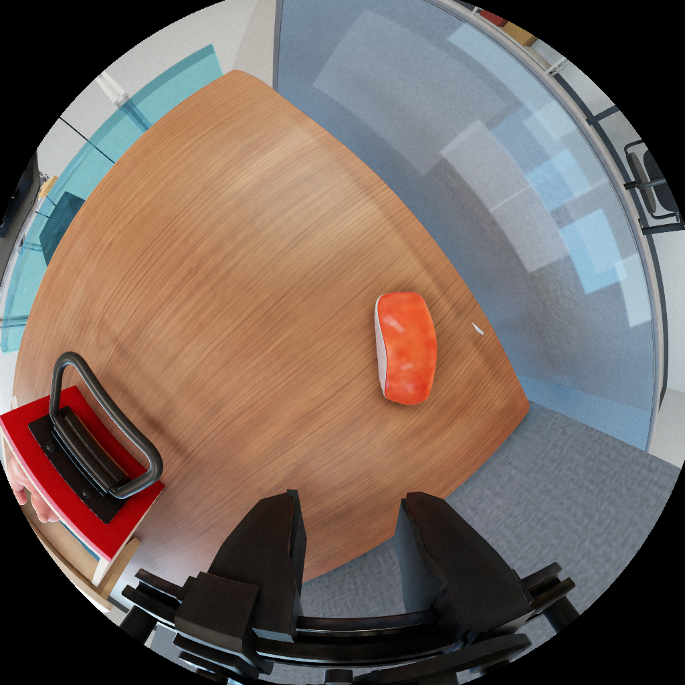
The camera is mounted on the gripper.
how far pixel (x=383, y=496) from the wooden drawer near (x=93, y=468)
I need it in inches.

Best guess: 8.0 in.

Camera distance of pixel (x=383, y=496)? I need it in inches.

Pixel (x=383, y=496) sits about 6.2 in away.

Quick one: depth of pixel (x=173, y=134)? I need it in inches.

It's about 4.3 in away.

Depth estimate for the wooden drawer near (x=93, y=468), please. I need it in inches.

Close to 3.4 in.

